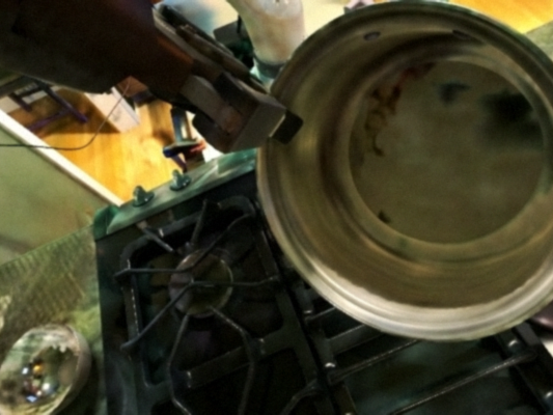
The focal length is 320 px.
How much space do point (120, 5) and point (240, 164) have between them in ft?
1.56

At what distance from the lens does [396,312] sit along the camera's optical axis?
0.667ft

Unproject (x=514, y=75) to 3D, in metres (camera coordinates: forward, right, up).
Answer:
(0.189, 0.141, 0.079)

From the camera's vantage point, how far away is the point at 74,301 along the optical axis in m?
0.52

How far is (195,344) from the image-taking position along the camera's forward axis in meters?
0.44

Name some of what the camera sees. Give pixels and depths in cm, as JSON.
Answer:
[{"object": "silver saucepan", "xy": [469, 158], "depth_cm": 21.9}, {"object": "stove knob", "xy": [138, 196], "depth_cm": 58.9}, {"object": "gas stove grate", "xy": [324, 350], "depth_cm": 38.1}, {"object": "shiny bowl", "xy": [52, 349], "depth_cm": 47.4}]

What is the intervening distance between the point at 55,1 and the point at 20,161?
1.07 meters

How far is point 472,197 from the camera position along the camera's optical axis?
225mm

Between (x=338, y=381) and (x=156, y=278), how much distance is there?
1.019 feet

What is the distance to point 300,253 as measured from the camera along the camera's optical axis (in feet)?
0.80

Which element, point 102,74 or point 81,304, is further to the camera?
point 81,304

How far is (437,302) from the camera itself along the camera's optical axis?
0.20 metres

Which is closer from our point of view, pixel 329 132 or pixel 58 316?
pixel 329 132

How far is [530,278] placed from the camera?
147 millimetres

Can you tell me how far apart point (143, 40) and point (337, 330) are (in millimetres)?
390

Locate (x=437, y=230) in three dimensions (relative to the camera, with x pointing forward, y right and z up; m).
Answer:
(0.249, 0.126, -0.018)

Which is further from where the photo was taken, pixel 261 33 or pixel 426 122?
pixel 261 33

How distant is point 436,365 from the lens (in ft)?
1.22
